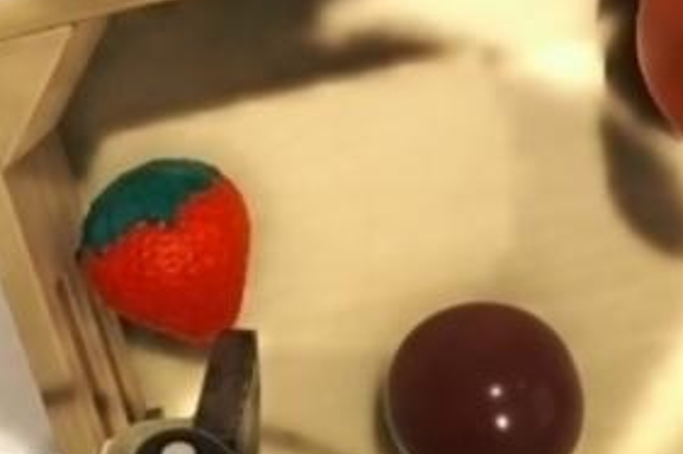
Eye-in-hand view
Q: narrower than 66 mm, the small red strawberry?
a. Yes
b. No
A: a
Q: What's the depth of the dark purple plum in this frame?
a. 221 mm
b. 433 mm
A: a
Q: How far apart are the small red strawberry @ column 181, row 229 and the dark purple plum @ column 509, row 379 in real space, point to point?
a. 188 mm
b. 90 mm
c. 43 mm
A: b
